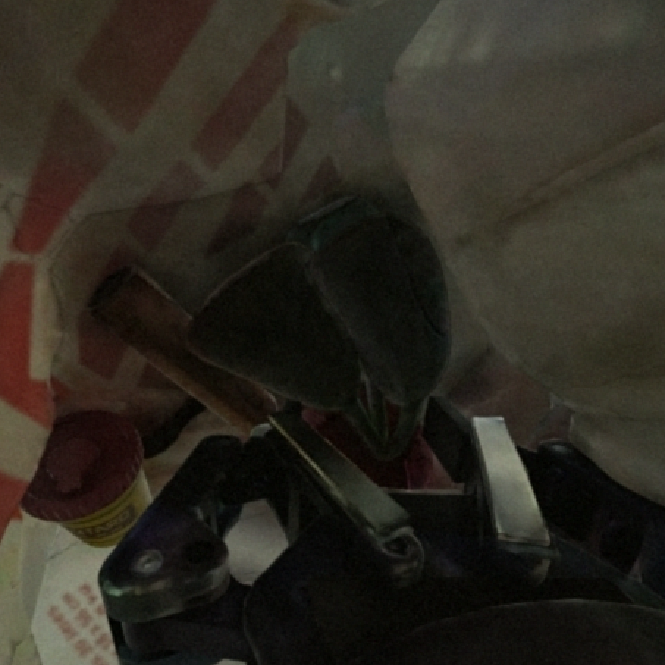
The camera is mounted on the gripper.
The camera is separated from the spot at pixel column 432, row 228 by 4in.
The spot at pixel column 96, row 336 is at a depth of 6in.
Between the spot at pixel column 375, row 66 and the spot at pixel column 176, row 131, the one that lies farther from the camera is the spot at pixel column 375, row 66.
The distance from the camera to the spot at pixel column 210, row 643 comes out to 2in.
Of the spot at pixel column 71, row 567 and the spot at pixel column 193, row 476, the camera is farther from the spot at pixel column 71, row 567.
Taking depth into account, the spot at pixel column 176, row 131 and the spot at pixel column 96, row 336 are 4in apart.
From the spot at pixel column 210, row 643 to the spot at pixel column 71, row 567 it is 7in.
